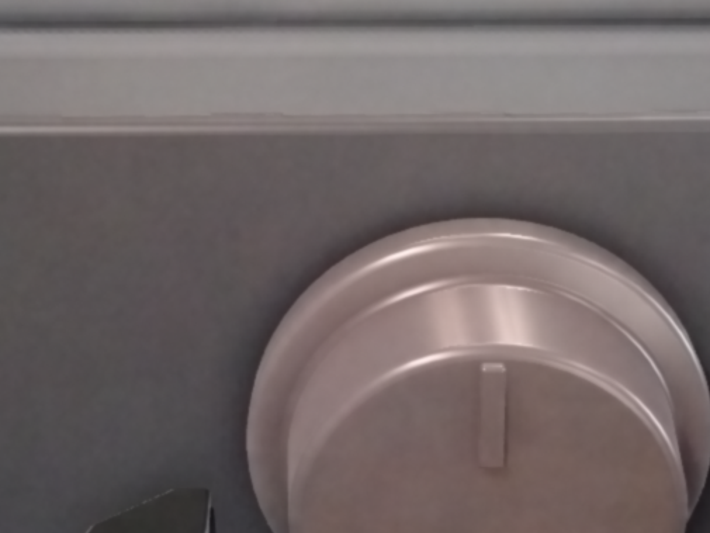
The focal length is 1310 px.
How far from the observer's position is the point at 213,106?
132 millimetres

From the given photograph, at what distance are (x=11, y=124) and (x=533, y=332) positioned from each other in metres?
0.056

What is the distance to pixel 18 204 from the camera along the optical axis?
0.441ft

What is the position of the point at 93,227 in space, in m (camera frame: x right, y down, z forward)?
(-0.027, -0.004, 0.135)

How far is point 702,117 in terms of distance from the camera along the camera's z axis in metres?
0.130

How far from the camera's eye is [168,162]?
0.433ft

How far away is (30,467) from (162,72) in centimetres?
4.8

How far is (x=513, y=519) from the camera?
127 mm

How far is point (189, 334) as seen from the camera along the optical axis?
14.0 cm

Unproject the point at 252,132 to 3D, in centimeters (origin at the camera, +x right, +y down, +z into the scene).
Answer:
(-1.0, -1.3, 13.0)

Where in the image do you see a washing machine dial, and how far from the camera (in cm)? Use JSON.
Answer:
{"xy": [543, 373], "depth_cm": 12.0}

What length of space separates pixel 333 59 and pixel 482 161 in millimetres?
18

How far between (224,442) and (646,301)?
4.9 cm

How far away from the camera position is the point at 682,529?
127 millimetres

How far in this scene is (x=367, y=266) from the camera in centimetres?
13.0
